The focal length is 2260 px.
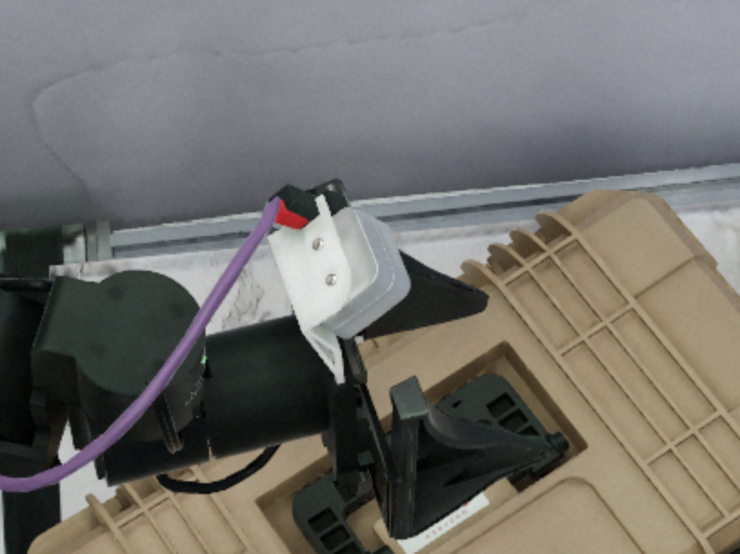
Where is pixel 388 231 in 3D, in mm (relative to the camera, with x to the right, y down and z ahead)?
(8, -20, 980)

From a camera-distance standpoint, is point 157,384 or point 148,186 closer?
point 157,384

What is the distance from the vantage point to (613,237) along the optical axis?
1.299 metres

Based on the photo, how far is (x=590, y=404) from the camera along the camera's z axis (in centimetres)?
125.2

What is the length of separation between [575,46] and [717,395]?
31.0cm

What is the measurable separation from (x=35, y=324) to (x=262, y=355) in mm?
105

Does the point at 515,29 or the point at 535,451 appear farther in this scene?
the point at 515,29

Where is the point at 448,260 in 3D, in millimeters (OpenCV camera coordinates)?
(53, -11, 1542)

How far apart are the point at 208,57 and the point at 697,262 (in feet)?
1.152

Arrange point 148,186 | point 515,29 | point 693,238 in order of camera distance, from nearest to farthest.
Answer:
point 693,238, point 515,29, point 148,186

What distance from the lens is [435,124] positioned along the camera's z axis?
5.057 feet

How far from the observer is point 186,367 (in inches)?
37.13

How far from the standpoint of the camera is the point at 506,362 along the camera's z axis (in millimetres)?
1286

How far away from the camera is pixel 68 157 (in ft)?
5.008

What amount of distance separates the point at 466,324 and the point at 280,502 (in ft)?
0.477

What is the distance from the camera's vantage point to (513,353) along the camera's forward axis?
1273mm

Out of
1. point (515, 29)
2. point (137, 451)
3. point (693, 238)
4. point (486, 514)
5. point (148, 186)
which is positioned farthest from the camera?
point (148, 186)

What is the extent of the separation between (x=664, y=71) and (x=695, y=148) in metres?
0.106

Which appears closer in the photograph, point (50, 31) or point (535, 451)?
point (535, 451)

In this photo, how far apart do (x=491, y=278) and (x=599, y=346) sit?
0.073m

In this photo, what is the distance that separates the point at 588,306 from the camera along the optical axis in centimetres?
128.1

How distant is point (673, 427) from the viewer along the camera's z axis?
49.06 inches

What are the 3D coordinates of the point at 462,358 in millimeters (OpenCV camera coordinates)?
(52, 46, 1270)
